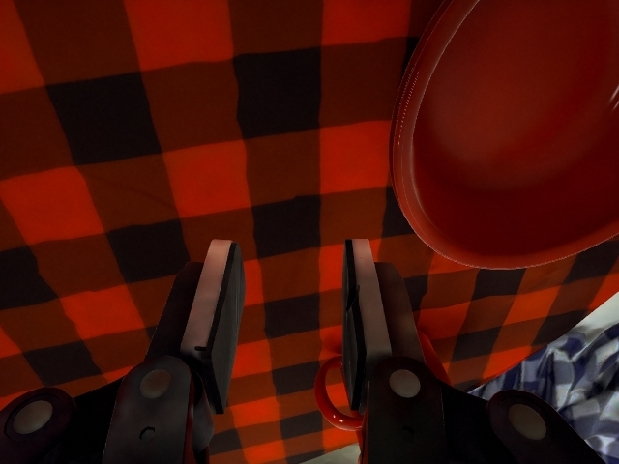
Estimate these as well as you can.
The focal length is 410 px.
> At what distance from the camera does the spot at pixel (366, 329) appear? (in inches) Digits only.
3.2
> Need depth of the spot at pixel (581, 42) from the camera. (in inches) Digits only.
7.8
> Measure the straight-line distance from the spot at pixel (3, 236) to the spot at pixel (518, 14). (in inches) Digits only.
10.8
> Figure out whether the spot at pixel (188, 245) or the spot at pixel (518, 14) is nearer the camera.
spot at pixel (518, 14)
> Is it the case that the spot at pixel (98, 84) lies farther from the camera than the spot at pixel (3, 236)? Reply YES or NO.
NO.
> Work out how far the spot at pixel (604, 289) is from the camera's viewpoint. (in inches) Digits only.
14.0
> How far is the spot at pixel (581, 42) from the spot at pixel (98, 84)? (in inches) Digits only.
8.8
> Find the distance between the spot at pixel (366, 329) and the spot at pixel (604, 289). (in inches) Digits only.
14.4
